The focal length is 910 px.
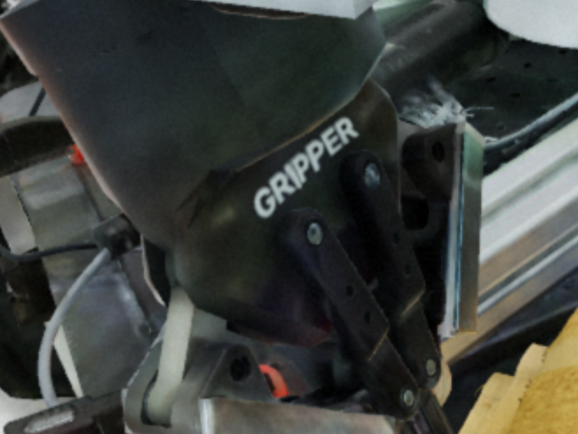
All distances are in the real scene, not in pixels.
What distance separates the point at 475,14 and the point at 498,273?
0.207 metres

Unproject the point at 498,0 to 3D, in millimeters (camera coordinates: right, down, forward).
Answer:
(109, -112, 480)

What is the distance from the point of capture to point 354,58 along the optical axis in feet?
0.621

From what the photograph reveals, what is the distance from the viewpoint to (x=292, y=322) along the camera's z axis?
21.0 centimetres

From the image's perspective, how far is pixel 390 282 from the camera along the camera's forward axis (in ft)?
0.741

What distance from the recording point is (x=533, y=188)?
39.2 cm

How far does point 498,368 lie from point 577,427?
11.0cm

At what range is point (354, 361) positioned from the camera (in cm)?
22.3

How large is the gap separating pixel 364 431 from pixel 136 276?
25.1cm

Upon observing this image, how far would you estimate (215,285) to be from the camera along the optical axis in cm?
19.4

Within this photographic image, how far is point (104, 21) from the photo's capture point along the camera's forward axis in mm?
172

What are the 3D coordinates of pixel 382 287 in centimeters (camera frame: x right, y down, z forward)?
(2.3, 1.8, 22.8)

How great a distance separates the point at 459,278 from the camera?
24.4 centimetres

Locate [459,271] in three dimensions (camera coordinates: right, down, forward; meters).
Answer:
(0.046, 0.015, 0.244)

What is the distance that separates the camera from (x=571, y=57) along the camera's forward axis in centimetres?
54.6
